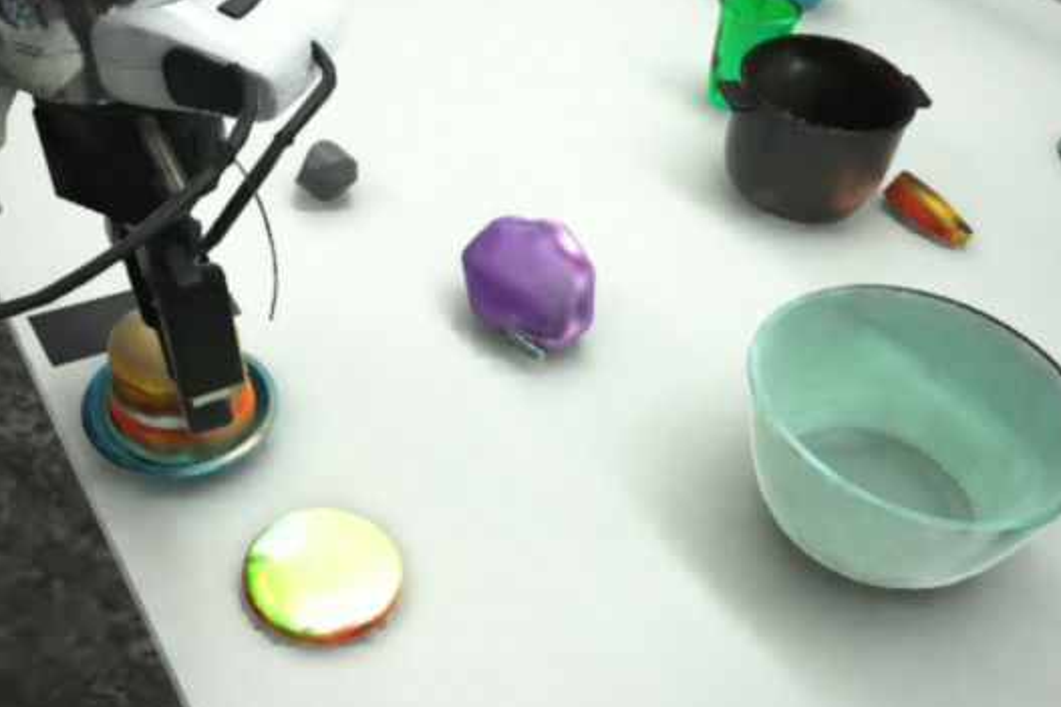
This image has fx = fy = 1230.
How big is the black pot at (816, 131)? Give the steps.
Real size ≈ 13.4 cm
Edge pixels: (753, 205), (855, 44)
Size in pixels = √((855 − 753)² + (205 − 44)²) = 191 px
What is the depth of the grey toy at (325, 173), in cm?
77.7
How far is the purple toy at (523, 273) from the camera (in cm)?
68.7
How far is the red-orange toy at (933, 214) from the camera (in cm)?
83.7
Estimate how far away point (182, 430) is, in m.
0.584
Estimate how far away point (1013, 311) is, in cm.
76.5
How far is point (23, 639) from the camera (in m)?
1.439
